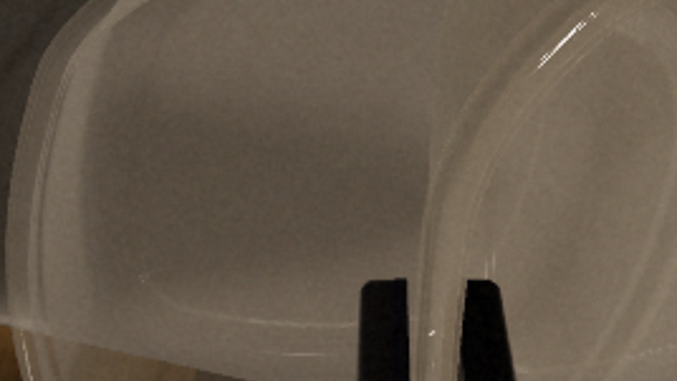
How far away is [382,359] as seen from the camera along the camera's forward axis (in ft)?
0.410

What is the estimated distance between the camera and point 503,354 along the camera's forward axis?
125 millimetres

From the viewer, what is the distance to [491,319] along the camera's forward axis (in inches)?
5.14

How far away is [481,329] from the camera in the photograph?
0.129 meters
